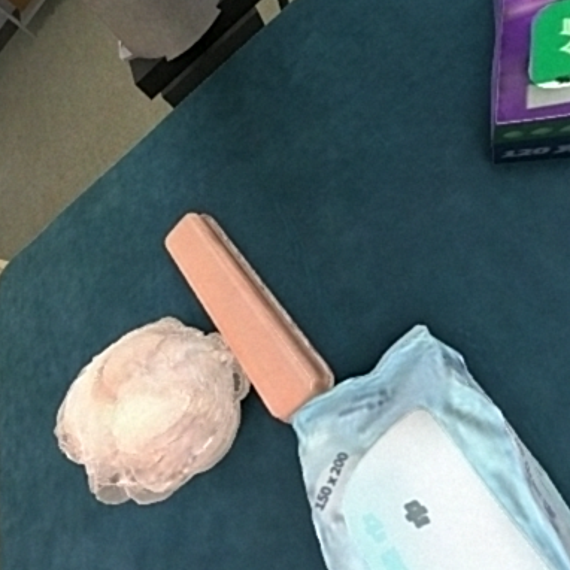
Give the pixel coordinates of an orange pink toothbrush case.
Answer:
[202,263]

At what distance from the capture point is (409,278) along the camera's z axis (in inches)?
7.54

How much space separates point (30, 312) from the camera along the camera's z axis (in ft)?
1.281

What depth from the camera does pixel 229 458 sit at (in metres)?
0.219

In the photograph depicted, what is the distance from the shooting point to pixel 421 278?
0.617 ft

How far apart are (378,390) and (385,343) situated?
3.6cm

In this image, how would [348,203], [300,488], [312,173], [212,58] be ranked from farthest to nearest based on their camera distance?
[212,58]
[312,173]
[348,203]
[300,488]

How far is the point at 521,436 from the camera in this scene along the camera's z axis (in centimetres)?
14.6

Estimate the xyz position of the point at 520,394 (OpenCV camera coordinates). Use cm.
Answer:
(12.9, 6.1, 15.1)

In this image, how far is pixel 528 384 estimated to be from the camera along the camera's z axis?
150 mm

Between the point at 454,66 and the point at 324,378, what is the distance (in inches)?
9.30

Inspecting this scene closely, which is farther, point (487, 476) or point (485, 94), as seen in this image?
point (485, 94)

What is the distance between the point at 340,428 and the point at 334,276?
10.3 centimetres

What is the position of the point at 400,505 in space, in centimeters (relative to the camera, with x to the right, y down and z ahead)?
(5.1, 9.7, 12.1)

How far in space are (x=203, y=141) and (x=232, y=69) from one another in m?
0.080

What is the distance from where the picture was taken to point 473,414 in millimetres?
121

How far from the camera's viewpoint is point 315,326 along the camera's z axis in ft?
0.700

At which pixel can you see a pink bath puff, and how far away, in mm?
(130, 426), 169 mm
